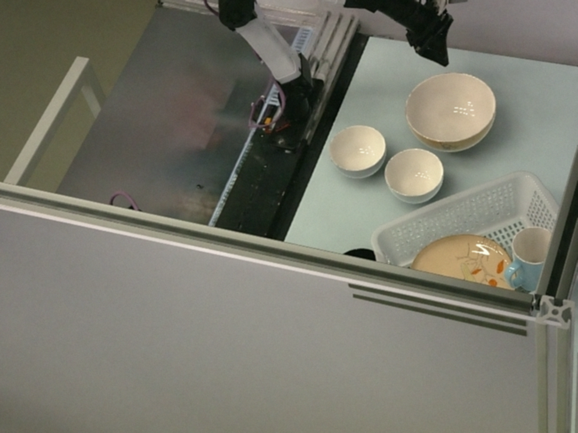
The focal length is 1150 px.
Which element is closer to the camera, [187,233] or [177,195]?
[187,233]

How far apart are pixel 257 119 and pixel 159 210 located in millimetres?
307

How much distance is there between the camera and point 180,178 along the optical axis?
251.5cm

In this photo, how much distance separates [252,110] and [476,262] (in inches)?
25.14

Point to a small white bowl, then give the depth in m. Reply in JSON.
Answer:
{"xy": [421, 177], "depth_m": 2.384}

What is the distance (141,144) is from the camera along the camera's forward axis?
2591mm

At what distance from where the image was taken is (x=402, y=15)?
2.29 m

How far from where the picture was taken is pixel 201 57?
2713 mm

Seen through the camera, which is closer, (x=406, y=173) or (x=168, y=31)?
(x=406, y=173)

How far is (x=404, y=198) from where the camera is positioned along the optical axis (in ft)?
7.60

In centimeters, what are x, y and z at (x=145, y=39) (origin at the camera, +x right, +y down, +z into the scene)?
(-34.6, -42.8, 278.2)

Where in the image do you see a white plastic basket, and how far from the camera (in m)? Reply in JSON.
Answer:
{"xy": [384, 249], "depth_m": 2.224}

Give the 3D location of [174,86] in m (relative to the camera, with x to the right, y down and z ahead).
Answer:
(-0.264, -0.301, 2.674)

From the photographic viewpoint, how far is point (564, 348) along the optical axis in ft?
3.47

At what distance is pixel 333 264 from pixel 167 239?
174mm

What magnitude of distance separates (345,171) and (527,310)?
1.33 m

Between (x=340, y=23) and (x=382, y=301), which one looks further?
(x=340, y=23)

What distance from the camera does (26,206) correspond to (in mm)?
1228

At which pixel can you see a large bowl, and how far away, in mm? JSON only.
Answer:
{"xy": [445, 103], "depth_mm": 2467}

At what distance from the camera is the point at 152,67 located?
2724mm
